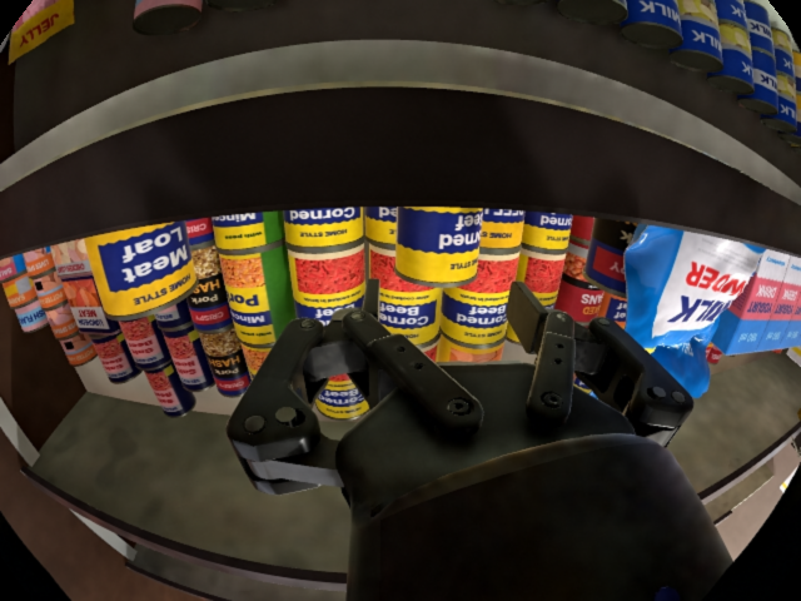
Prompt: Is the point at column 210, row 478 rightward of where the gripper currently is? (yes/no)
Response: no

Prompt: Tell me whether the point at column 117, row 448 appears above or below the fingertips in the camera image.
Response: below

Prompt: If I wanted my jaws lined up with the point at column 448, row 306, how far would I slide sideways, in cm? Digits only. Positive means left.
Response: -2.0

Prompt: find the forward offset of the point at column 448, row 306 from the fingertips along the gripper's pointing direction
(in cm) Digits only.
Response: 9.1

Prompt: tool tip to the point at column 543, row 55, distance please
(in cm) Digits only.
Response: 26.9

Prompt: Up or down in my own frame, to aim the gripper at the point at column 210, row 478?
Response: down

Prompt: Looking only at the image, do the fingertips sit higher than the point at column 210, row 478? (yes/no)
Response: yes

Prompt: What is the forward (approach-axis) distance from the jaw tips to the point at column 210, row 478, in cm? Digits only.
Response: 3.1

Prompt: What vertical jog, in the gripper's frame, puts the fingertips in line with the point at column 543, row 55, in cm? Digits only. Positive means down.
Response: -18.0

